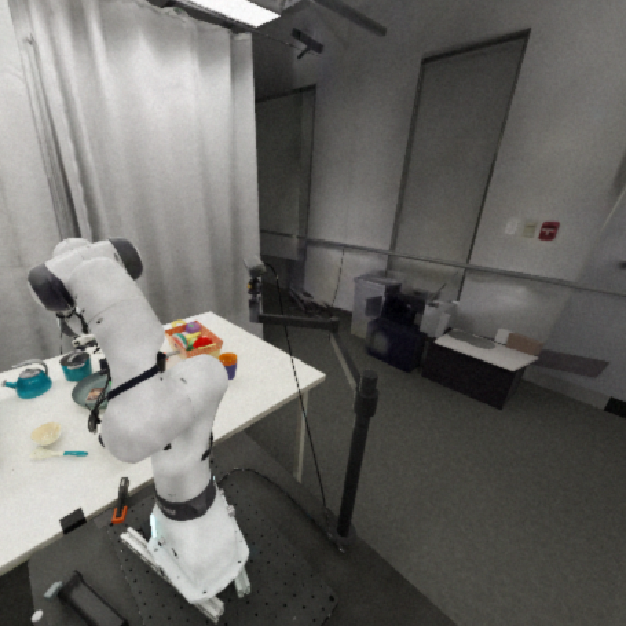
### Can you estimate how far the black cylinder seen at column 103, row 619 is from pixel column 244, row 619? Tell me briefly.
The distance is about 254 millimetres.

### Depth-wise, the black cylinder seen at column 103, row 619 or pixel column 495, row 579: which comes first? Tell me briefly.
The black cylinder seen at column 103, row 619, it seems.

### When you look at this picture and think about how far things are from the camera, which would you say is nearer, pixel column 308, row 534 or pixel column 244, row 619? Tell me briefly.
Pixel column 244, row 619 is the nearer one.

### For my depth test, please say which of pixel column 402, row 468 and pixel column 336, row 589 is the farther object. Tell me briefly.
pixel column 402, row 468

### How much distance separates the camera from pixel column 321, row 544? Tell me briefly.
About 728 millimetres from the camera.

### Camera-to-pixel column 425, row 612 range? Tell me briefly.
Pixel column 425, row 612 sits about 649 millimetres away.

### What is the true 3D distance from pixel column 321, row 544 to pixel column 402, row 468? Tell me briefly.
Roughly 1379 millimetres.

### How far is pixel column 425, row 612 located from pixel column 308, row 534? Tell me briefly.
Somewhere around 249 millimetres.

